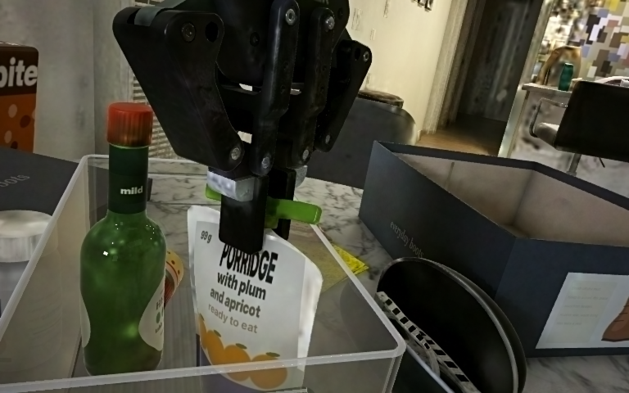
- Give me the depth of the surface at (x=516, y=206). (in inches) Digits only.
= 28.3
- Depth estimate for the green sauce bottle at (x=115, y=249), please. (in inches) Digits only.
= 10.4
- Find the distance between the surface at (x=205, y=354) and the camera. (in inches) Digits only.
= 9.4
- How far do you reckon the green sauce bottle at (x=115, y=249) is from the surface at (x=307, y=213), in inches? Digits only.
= 5.2
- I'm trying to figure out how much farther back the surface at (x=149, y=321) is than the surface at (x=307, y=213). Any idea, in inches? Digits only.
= 3.6
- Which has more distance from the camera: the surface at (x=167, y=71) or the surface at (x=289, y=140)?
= surface at (x=289, y=140)
